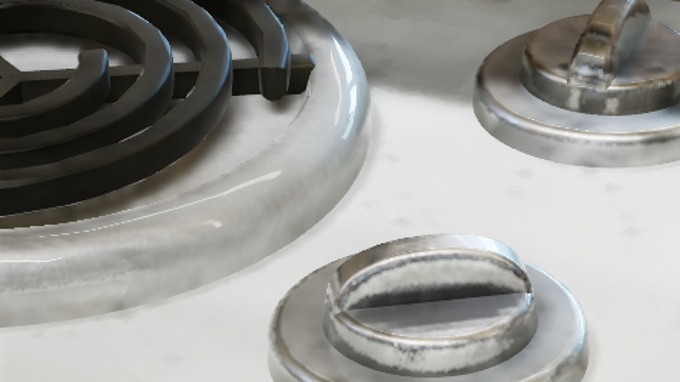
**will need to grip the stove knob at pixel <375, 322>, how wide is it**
approx. 24 mm

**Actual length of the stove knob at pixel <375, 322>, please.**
approx. 35 mm

